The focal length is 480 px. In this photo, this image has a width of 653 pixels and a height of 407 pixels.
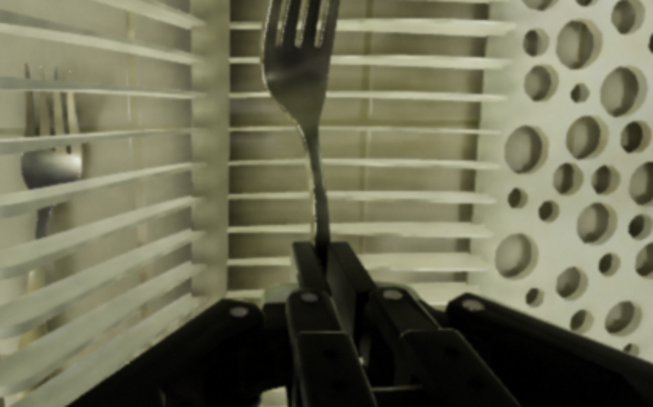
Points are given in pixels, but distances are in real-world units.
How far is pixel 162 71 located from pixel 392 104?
0.112 metres

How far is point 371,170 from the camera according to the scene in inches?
9.72

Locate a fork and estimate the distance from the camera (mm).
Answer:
(307, 62), 162 mm

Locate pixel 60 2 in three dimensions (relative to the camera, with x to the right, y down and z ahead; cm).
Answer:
(-12.0, -8.9, 19.2)

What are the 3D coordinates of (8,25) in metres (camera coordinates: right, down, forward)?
(-0.079, -0.044, 0.104)

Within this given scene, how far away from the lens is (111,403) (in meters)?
0.078

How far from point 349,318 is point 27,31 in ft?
0.391

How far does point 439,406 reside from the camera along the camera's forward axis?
0.088m

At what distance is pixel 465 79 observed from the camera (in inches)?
9.92

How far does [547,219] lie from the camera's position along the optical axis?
26.9 centimetres

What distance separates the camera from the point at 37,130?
7.80 inches

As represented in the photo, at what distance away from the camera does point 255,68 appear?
0.726 ft

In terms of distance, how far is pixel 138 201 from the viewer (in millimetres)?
217
